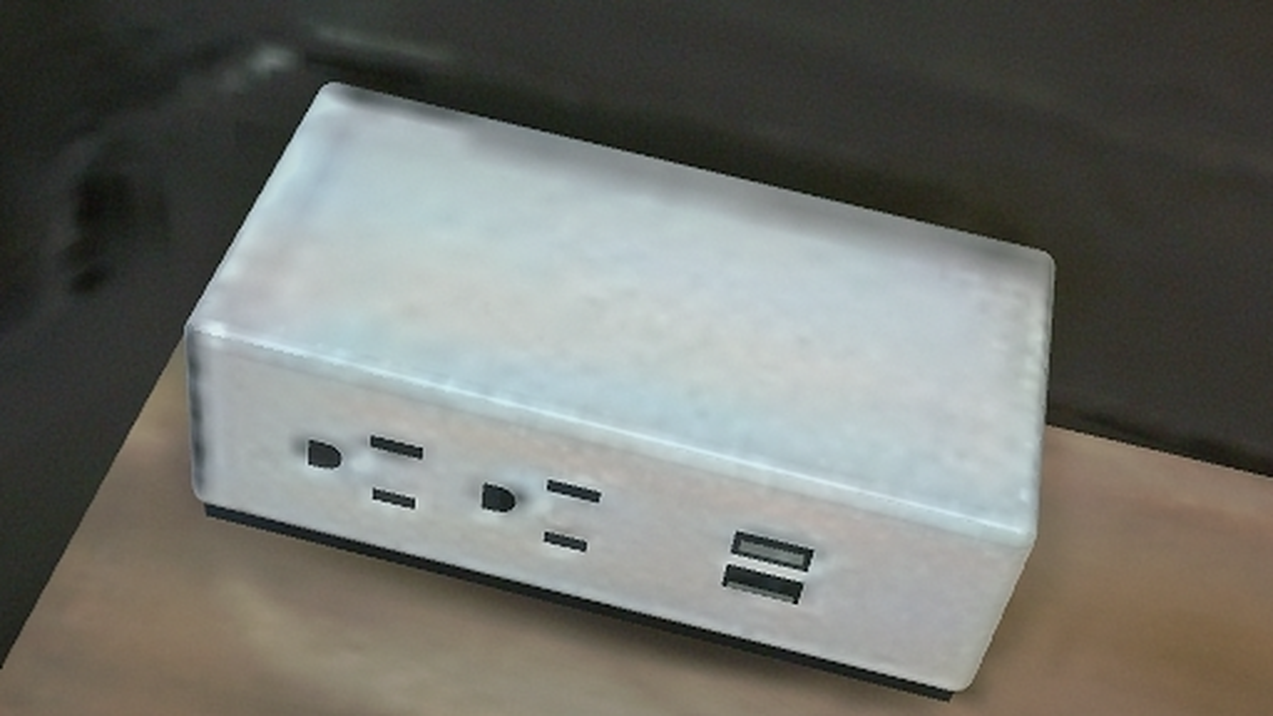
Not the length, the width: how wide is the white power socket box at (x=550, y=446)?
8.2 centimeters.

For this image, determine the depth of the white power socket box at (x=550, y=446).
29.6 centimeters.

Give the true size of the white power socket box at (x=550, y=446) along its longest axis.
13.7 centimeters.

